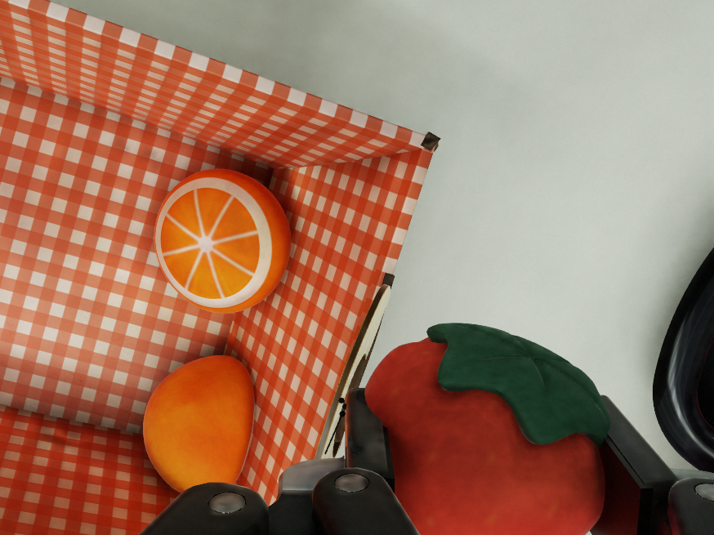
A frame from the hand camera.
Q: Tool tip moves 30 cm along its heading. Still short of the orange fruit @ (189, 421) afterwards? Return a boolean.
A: False
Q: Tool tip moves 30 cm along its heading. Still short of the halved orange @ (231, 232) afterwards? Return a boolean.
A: False
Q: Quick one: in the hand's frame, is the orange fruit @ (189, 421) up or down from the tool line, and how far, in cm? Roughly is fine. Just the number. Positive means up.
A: -6
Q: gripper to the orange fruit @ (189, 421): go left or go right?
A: left
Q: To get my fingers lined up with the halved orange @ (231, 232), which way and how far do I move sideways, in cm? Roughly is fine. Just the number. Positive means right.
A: -7
